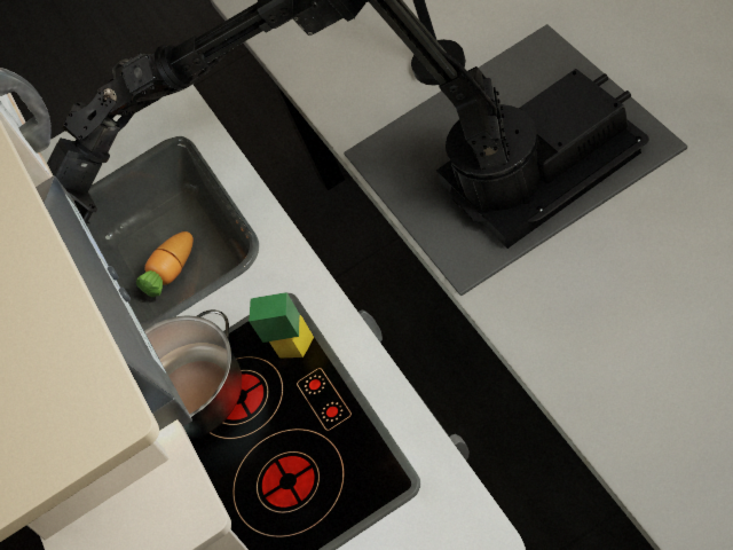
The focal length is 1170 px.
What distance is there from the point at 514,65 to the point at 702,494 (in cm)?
61.3

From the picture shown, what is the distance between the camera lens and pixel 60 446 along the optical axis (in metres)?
0.670

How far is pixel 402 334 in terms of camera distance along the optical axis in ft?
5.964

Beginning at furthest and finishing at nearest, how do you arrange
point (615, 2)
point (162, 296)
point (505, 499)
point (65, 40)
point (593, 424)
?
point (65, 40) > point (505, 499) > point (615, 2) > point (162, 296) > point (593, 424)

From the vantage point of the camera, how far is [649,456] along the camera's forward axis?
1129 mm

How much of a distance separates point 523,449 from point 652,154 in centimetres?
51.0

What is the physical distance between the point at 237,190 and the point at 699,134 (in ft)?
1.738

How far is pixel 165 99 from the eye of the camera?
1.434 m

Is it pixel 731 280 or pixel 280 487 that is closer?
pixel 280 487

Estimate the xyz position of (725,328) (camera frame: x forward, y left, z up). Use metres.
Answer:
(1.185, -0.365, -0.054)

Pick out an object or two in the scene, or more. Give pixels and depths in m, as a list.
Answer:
- yellow block (282,348): 1.142 m
- green block (276,324): 1.099 m
- orange toy carrot (180,245): 1.330 m

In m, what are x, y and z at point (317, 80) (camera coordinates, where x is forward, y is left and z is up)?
(1.561, 0.065, 0.260)

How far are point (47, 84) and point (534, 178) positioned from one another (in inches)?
56.40

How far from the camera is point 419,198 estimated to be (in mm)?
1387

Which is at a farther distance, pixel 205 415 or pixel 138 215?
pixel 138 215

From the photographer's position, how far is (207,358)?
1.181 meters

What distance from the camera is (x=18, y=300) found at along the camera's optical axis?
745mm

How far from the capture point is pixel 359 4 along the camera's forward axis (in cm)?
109.4
